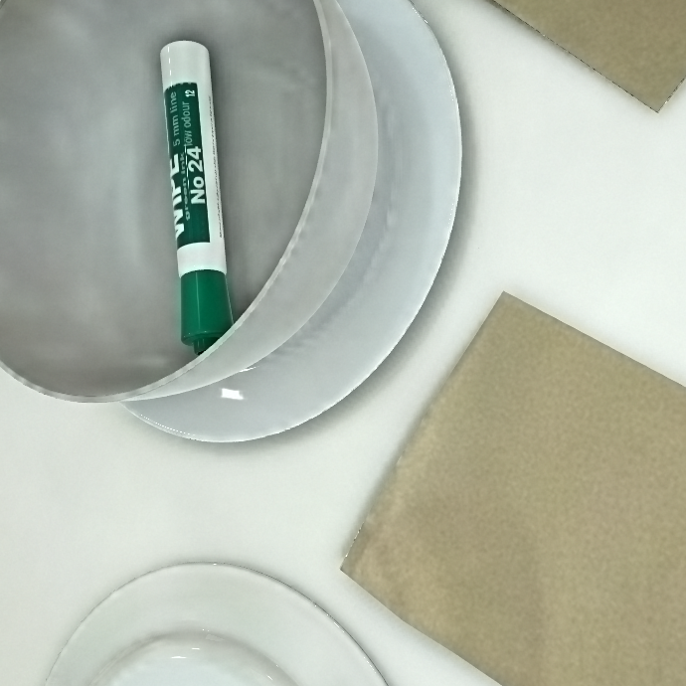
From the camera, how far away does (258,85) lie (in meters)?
0.344

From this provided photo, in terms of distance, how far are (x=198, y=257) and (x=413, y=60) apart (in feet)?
0.334

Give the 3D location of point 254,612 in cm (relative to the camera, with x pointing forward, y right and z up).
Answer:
(32.1, -3.1, -9.5)

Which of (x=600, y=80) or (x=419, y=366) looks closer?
(x=600, y=80)

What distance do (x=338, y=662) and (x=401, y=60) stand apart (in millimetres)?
206

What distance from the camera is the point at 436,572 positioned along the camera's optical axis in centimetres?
28.3

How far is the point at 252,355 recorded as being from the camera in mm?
278

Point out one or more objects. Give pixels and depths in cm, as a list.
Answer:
- green white marker [194,71]: 33.7 cm

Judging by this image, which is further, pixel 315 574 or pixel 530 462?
pixel 315 574

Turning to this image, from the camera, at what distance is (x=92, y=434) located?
378 millimetres

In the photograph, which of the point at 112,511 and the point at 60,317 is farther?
the point at 112,511

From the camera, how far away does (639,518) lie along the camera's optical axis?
256mm

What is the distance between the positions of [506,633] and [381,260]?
0.127 meters

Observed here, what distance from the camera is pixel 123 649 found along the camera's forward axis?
347 millimetres

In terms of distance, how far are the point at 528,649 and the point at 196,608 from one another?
4.98 inches

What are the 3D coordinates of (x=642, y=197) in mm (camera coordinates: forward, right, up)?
(268, 92, 45)

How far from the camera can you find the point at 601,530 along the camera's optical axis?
0.860 feet

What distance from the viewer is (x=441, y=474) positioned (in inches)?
11.31
